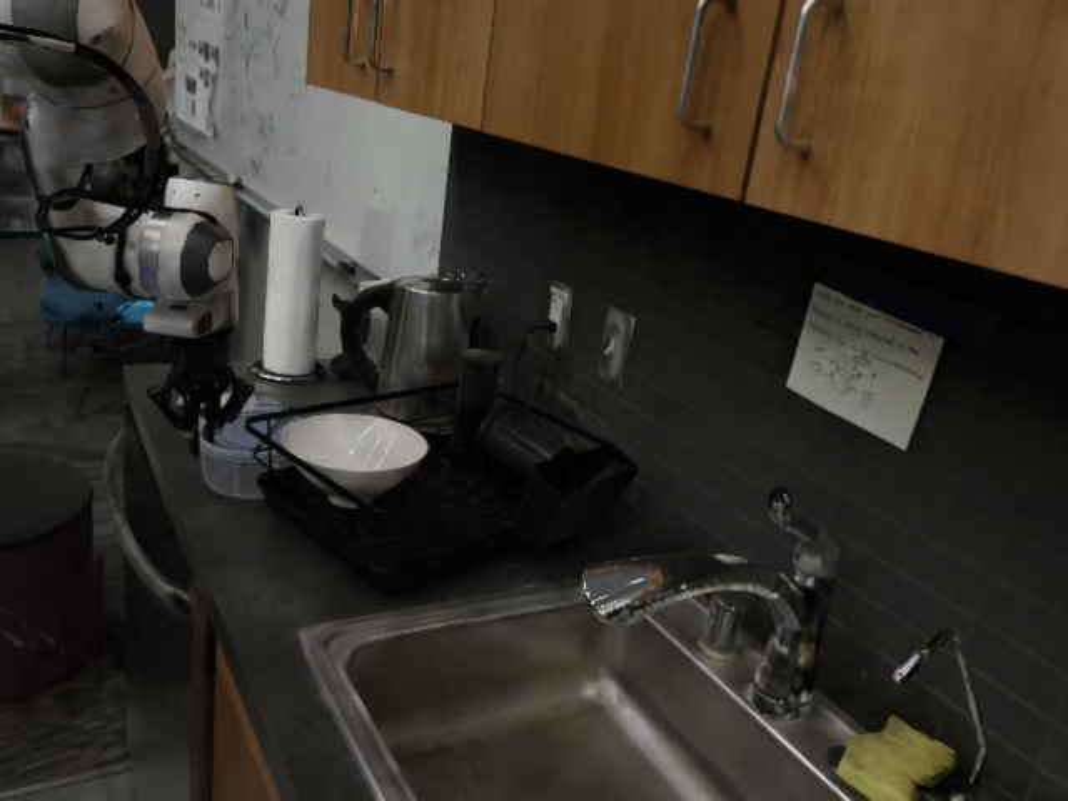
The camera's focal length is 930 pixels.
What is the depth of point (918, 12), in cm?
58.9
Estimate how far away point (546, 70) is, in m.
0.965
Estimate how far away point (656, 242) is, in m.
1.293
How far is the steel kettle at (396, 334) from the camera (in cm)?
157.6
